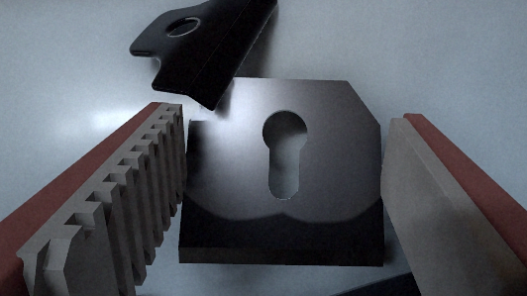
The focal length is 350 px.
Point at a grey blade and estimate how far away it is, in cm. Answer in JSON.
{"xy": [317, 234], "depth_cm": 7.4}
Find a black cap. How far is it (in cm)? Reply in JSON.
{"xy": [187, 57], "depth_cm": 7.8}
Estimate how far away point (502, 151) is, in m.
0.09
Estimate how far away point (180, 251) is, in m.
0.07
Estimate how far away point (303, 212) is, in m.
0.07
